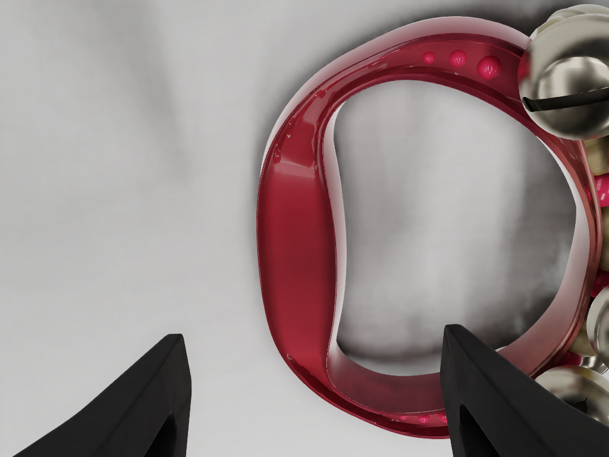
Query: Does the spot at pixel [56, 88] or the spot at pixel [163, 453] sit farther from the camera?
Result: I think the spot at pixel [56, 88].
Query: Find the distance between the spot at pixel [325, 361] and the camera.
Result: 5.7 inches or so.
Query: Estimate, in the real 3D scene, the distance from the spot at pixel [163, 453] to the spot at pixel [17, 374].
Result: I'd say 3.3 inches.
Query: i need the depth for the spot at pixel [287, 410]
Result: That's 6.9 inches.
Query: Quick one: depth of the spot at pixel [537, 272]?
Result: It's about 6.0 inches away.
Query: the spot at pixel [485, 197] vs the spot at pixel [17, 374], which is further away
Result: The spot at pixel [17, 374] is further.
Query: The spot at pixel [485, 197] from the spot at pixel [56, 88], distance?
Result: I'd say 3.8 inches.
Query: I need the actual distance from the spot at pixel [537, 272] to the spot at pixel [287, 410], not the on-screen one.
Result: Estimated: 3.1 inches.
